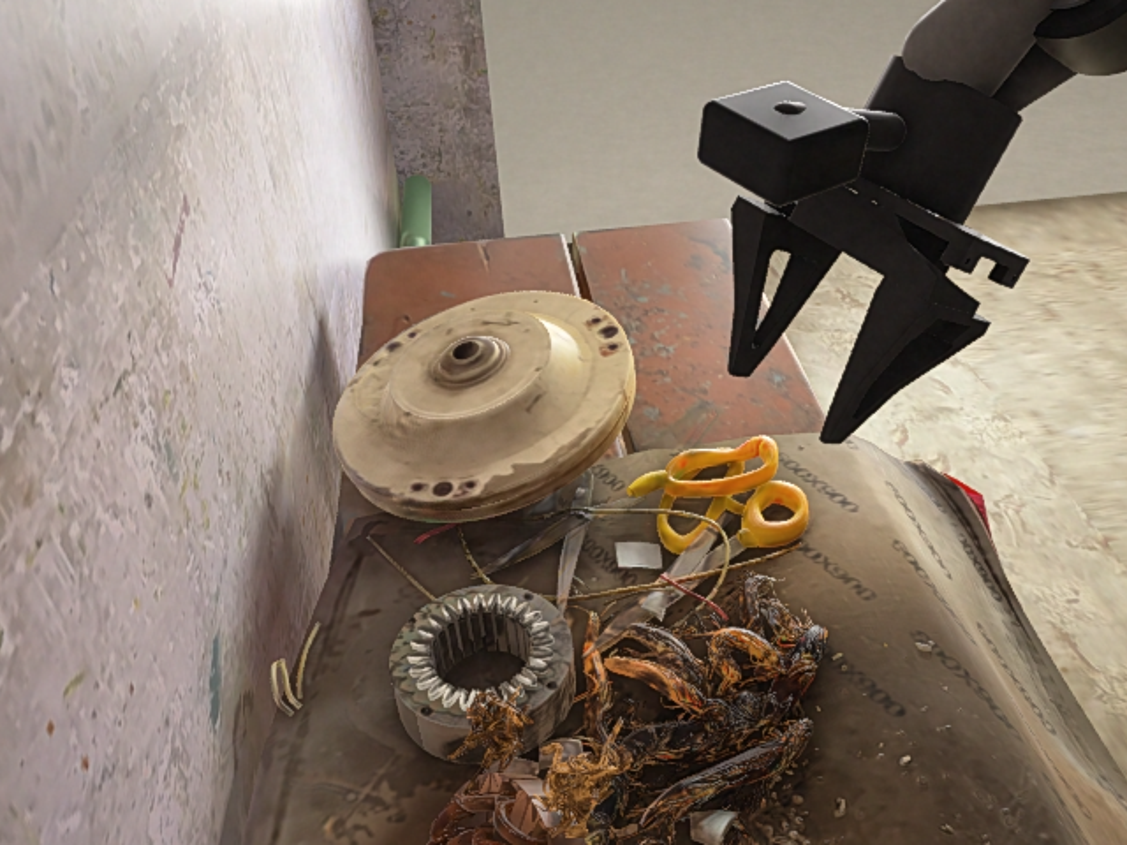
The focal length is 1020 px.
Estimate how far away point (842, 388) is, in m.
0.406
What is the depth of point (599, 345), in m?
0.673
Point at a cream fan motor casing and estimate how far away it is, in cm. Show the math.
Position in the image: (407, 423)
Edges: (348, 475), (626, 336)
Size in pixels = sqrt((626 - 348)**2 + (475 - 336)**2) = 311 px
True size ~ 19.7 cm
Depth = focal length * true size / size in pixels = 1020 * 19.7 / 311 = 64.6 cm
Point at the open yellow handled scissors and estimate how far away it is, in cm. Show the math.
Position in the image: (756, 479)
Edges: (572, 498), (778, 459)
Size in pixels = sqrt((778 - 572)**2 + (498 - 459)**2) = 210 px
True size ~ 13.3 cm
Depth = focal length * true size / size in pixels = 1020 * 13.3 / 210 = 64.6 cm
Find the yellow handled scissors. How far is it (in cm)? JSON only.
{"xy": [763, 537], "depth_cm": 61.1}
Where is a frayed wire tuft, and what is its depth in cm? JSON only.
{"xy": [555, 796], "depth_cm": 34.6}
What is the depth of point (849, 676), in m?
0.534
